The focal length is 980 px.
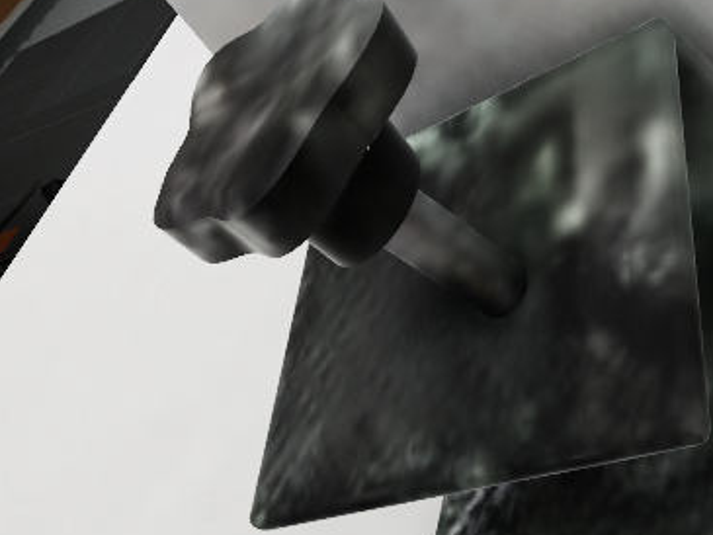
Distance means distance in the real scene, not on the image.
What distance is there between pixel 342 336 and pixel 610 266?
0.191 ft

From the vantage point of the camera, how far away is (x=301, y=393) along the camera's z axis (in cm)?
18.9

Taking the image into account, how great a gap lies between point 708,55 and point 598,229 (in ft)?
0.157

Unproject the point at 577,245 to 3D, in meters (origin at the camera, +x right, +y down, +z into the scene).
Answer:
(0.035, -0.004, 0.156)

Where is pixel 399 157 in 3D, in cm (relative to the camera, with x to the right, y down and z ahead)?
(0.6, -1.6, 14.2)

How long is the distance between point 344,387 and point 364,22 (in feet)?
0.256

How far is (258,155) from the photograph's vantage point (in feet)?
0.416

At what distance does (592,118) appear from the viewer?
16.6 centimetres

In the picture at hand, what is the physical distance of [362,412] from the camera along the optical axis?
17.5 centimetres

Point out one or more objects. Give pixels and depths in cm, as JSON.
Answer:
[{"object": "black clamp", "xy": [594, 325], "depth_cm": 14.7}]

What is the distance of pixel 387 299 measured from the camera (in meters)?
0.184

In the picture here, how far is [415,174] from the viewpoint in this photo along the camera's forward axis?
5.69 inches

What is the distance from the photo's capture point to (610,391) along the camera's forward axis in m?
0.140

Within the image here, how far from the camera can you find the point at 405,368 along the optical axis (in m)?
0.172

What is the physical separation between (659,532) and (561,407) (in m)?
0.047
